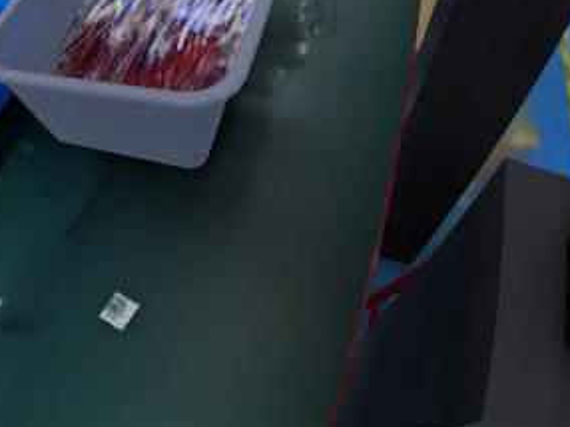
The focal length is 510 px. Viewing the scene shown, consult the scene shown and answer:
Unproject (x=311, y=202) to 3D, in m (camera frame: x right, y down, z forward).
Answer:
(0.012, -0.005, 0.232)

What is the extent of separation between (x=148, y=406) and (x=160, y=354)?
0.022 metres

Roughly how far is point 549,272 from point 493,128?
497mm

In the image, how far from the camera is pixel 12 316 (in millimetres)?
190

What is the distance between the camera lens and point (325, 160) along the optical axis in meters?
0.244

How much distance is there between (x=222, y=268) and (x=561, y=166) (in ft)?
4.304

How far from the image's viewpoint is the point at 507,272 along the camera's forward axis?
8.88 inches

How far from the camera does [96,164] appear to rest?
0.757 ft

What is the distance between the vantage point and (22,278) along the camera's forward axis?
199mm

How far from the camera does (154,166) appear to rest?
233 millimetres

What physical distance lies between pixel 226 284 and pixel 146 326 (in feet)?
0.122

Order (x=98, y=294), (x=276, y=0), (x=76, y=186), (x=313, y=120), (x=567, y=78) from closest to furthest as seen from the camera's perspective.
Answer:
(x=98, y=294) < (x=76, y=186) < (x=313, y=120) < (x=276, y=0) < (x=567, y=78)

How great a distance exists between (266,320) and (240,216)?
0.049 m

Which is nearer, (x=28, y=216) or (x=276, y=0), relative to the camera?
(x=28, y=216)

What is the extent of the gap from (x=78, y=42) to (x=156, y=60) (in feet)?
0.143

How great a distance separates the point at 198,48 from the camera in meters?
0.232

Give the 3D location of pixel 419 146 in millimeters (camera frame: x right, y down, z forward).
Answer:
(205, -98, 750)

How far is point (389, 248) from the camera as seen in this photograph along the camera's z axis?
40.80 inches

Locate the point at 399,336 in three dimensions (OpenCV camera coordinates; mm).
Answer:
(91, 97, 388)

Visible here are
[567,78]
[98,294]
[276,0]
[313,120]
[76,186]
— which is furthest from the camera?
[567,78]

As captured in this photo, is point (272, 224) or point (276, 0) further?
point (276, 0)

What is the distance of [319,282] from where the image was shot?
0.701 ft

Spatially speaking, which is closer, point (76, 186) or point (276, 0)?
point (76, 186)
